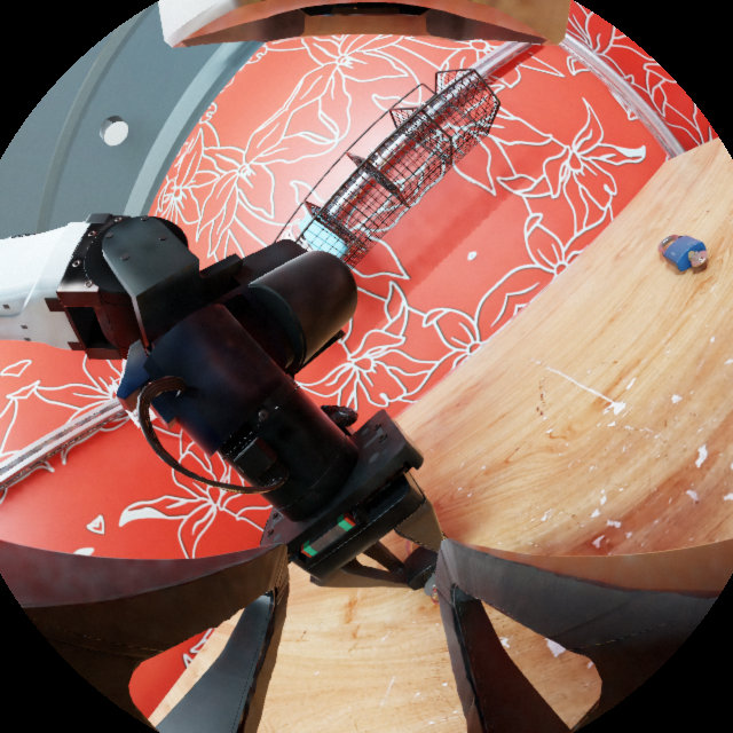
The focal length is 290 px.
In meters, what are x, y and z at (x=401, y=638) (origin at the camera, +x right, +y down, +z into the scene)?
(0.021, 0.163, 0.118)

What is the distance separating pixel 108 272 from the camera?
0.301 feet

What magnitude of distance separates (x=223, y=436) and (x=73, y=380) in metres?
0.617

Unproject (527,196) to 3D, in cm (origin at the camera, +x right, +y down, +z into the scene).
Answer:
(29.5, -31.2, 41.1)

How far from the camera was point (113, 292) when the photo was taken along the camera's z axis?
9.1 centimetres

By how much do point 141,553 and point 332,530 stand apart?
48.3 cm

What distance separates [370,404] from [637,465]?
21.53 inches

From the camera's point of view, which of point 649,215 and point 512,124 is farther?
point 512,124

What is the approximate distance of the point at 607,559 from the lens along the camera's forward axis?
22 millimetres

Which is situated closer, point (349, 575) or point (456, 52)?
point (349, 575)

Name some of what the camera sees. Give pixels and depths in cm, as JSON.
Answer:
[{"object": "black wire basket", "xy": [362, 164], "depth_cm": 31.4}, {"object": "blue padlock", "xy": [676, 258], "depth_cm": 12.9}]

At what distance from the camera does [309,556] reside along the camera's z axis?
116 mm

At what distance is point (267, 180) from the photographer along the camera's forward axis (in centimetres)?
52.3

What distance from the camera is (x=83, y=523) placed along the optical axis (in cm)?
26.1

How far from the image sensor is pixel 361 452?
0.470 feet

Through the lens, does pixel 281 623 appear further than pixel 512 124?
No

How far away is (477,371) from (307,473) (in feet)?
1.188

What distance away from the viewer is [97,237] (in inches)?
3.67
